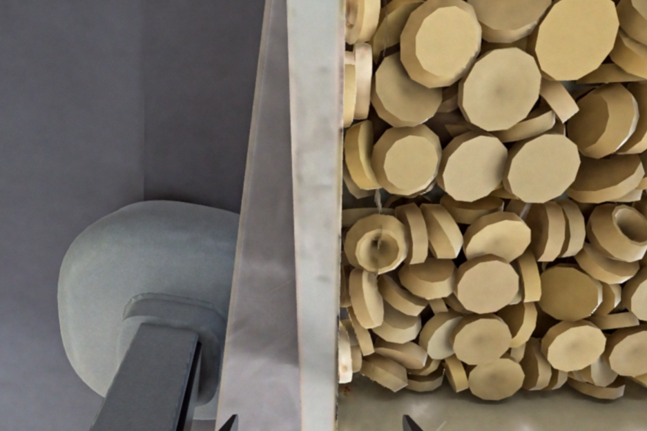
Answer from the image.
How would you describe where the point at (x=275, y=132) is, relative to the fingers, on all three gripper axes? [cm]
left by 2.8 / up by 12.2 / forward by 12.2

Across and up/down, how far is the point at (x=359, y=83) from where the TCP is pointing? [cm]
right by 2.0 / up by 14.3

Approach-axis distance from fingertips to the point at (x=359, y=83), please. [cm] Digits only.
7.2

